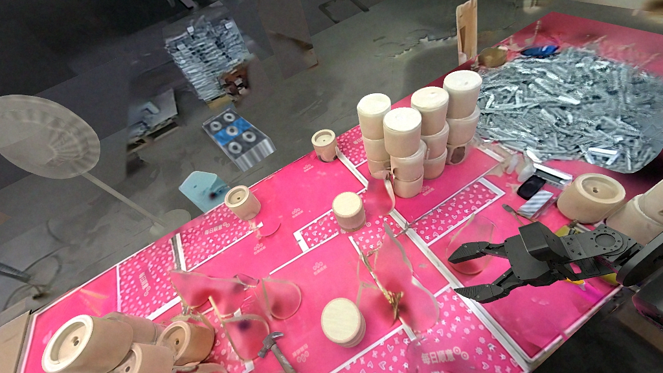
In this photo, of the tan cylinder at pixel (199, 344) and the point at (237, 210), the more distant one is the point at (237, 210).
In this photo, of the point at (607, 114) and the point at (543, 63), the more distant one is the point at (543, 63).
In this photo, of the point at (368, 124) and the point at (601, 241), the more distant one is the point at (368, 124).
